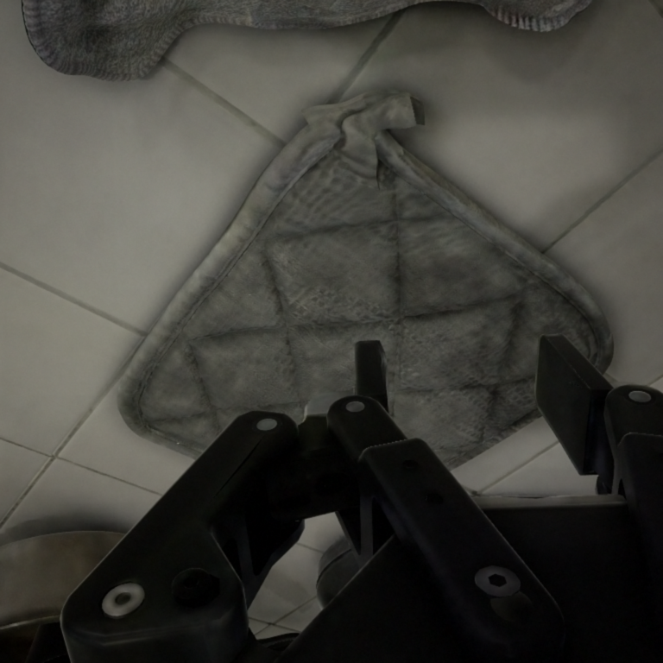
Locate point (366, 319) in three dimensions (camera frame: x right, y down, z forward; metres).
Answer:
(0.016, -0.005, 0.264)

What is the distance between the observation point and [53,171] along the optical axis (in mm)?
220

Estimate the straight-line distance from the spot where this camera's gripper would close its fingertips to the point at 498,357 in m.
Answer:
0.119

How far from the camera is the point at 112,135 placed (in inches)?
8.34

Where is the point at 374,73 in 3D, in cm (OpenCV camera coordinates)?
(1.5, -8.8, 20.2)

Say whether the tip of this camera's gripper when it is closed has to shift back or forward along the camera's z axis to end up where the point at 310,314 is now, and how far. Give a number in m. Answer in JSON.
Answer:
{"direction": "forward", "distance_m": 0.085}

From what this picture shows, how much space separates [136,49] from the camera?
0.181 metres

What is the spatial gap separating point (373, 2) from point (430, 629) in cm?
16.4

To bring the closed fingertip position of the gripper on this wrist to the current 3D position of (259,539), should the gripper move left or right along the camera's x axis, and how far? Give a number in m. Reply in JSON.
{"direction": "left", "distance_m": 0.051}

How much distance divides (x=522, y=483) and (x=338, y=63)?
27.4 centimetres

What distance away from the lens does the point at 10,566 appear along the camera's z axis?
32.7 centimetres

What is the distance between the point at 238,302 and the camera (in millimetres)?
251

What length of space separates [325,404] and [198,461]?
0.124 feet

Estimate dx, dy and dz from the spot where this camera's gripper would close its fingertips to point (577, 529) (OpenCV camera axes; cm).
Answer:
(0.1, 2.0, -8.2)

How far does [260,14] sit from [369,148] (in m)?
0.054

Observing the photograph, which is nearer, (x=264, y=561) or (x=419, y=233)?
(x=264, y=561)

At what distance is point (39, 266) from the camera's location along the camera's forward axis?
0.809 feet

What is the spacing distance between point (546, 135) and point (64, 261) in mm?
197

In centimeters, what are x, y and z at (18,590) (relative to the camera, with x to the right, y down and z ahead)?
(-16.6, 13.7, 31.6)

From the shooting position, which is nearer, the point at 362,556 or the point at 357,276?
the point at 362,556

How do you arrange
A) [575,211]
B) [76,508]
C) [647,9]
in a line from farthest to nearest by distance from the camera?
[76,508] > [575,211] > [647,9]

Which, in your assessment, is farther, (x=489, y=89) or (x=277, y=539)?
(x=489, y=89)

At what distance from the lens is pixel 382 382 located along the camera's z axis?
5.50 inches

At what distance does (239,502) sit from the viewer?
0.337 ft

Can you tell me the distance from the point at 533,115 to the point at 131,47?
0.452 ft

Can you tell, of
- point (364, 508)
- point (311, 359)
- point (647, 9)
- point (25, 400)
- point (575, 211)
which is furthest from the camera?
point (25, 400)

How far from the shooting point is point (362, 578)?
0.083m
